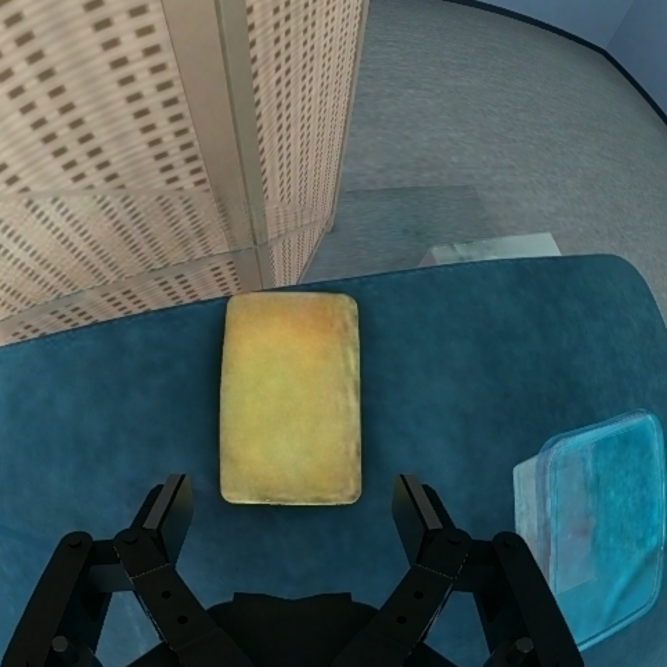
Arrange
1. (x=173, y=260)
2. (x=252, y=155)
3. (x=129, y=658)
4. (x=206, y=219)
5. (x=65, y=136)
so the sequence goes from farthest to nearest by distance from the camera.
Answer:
1. (x=173, y=260)
2. (x=206, y=219)
3. (x=252, y=155)
4. (x=65, y=136)
5. (x=129, y=658)

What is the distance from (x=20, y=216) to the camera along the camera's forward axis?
21.6 centimetres

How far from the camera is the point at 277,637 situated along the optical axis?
6.1cm

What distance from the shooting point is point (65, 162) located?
0.206 metres

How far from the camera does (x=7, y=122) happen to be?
143mm

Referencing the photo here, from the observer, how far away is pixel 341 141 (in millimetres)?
720

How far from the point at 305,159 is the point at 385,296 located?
39.4 cm

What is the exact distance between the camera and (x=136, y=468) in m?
0.178

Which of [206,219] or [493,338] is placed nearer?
[493,338]

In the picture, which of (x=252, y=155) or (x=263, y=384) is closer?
(x=263, y=384)

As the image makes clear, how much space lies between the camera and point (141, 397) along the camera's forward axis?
19.2cm

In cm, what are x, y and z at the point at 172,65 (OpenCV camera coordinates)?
(-10.8, -19.5, 18.8)

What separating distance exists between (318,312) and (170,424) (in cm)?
10.8

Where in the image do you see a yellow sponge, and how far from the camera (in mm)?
(267,443), 162 mm

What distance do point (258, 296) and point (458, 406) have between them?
5.42 inches

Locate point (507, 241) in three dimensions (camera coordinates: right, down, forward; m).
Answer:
(0.441, -0.233, 0.816)

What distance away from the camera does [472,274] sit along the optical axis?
0.245 metres

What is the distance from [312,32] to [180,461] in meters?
0.452
